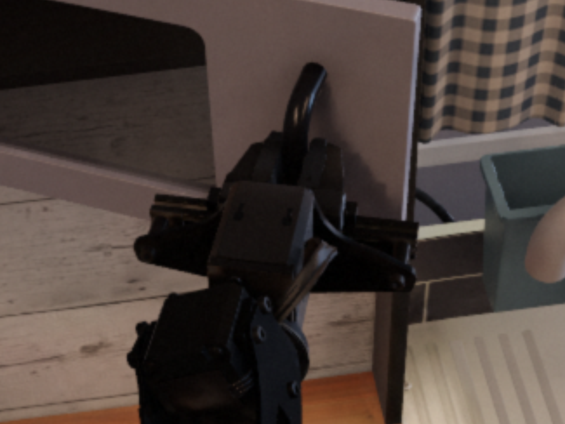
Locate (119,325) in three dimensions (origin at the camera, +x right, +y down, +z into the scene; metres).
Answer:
(-0.108, 0.076, 0.878)

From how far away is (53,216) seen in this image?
0.789 meters

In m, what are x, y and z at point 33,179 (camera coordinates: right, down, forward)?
(-0.116, -0.015, 0.616)

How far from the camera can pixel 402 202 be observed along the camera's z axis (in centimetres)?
54.8

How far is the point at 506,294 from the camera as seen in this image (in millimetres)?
920

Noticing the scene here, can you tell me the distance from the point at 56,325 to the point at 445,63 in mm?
307

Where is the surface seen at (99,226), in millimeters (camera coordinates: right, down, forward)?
(-111, 9, 802)

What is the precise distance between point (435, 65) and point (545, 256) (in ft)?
0.438

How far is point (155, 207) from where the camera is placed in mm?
485

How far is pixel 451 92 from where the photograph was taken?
0.800 m

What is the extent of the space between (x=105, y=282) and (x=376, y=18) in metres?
0.409

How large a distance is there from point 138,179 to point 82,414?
1.292 ft

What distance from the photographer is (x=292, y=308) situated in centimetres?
41.1

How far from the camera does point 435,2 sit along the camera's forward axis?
734 millimetres

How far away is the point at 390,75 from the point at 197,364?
15.7 cm

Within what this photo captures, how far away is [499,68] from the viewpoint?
778mm

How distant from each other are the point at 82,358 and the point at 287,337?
1.670 feet

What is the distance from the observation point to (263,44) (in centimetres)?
50.5
